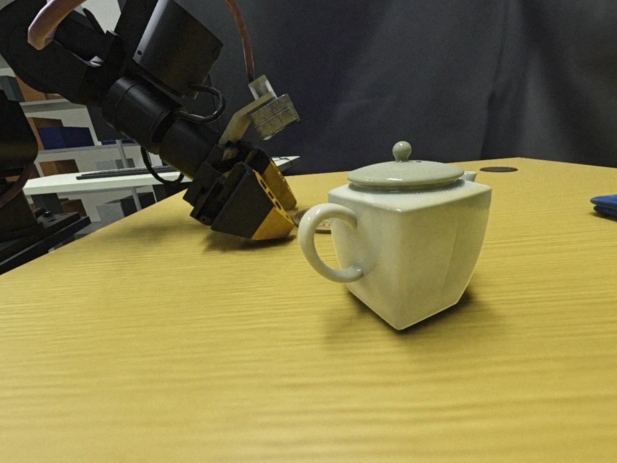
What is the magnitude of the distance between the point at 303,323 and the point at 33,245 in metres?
0.343

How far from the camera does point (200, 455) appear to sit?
8.4 centimetres

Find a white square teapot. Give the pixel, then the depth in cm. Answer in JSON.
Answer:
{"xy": [375, 236], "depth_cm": 10.7}

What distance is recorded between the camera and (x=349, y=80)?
102.0cm

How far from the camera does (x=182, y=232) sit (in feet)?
0.968

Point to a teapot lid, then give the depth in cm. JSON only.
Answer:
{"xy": [382, 177], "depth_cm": 10.6}

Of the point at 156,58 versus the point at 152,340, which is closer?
the point at 152,340

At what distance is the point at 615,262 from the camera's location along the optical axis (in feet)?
0.542

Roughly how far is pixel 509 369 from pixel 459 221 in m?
0.061

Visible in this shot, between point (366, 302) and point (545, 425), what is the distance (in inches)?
3.00

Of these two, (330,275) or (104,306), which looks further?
(104,306)

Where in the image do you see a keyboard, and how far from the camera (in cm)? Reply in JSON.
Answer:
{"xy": [133, 172], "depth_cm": 94.1}

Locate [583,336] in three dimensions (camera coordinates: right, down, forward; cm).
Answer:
(12.1, 4.6, 11.4)

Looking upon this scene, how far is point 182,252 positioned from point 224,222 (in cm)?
5.7

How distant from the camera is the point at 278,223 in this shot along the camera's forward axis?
23.1cm

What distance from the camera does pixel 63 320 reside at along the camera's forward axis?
15.8cm

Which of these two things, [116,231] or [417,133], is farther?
[417,133]

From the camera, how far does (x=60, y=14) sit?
0.436ft

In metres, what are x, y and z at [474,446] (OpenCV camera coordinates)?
(0.050, 0.066, 0.080)

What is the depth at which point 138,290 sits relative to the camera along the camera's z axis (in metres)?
0.183
